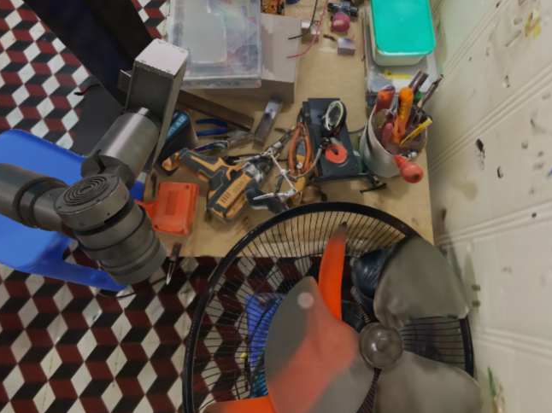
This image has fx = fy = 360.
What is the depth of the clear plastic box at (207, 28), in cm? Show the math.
True span ≈ 17.0 cm
Edge pixels: (166, 28), (261, 28)
Span in the image = 261 − 166 = 95 px
Depth = focal length × true span ÷ span in the image = 360 × 17.0 ÷ 95 = 64.4 cm
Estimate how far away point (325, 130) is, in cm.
68.2
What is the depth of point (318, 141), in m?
0.691
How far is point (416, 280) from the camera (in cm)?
61.5
